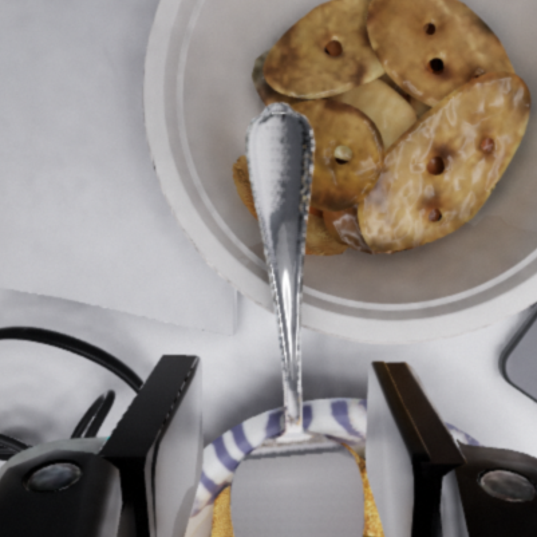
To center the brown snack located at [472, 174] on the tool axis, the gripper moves 0.07m right and 0.04m up.
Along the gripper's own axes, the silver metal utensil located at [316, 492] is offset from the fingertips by 0.01m right, 0.07m down and 0.09m forward.
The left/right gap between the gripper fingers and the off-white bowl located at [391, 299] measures 0.03m right.
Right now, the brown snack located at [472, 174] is 0.14m from the gripper tips.
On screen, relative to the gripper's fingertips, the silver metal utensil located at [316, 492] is lower.
